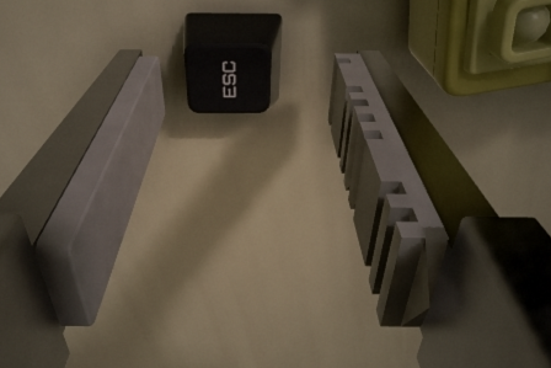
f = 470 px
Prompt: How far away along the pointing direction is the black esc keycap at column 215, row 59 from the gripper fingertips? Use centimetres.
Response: 0.5cm.

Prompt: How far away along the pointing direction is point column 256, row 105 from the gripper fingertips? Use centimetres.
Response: 0.5cm.

